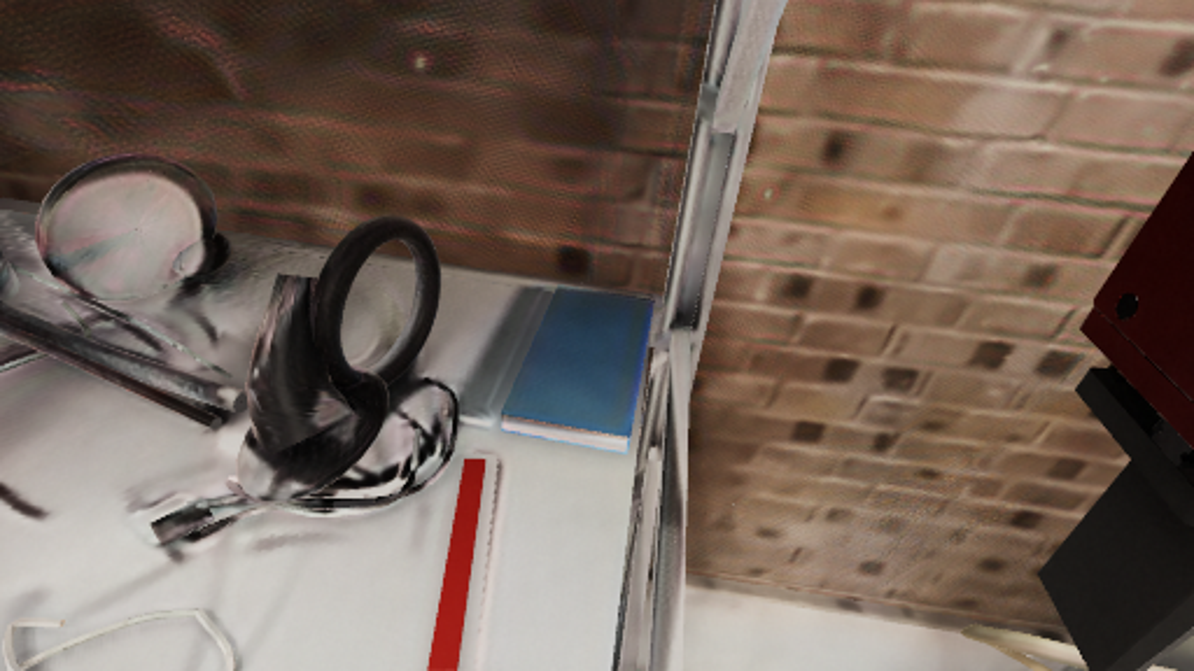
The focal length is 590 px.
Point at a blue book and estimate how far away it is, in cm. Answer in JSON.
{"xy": [567, 371], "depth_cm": 51.9}
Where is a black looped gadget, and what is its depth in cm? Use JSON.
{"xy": [288, 418], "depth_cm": 39.8}
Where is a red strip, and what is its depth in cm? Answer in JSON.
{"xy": [453, 581], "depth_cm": 37.1}
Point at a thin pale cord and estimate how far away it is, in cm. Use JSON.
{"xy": [5, 646], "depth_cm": 31.3}
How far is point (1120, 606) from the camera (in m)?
0.14
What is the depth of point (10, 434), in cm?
43.9
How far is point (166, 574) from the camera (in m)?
0.36
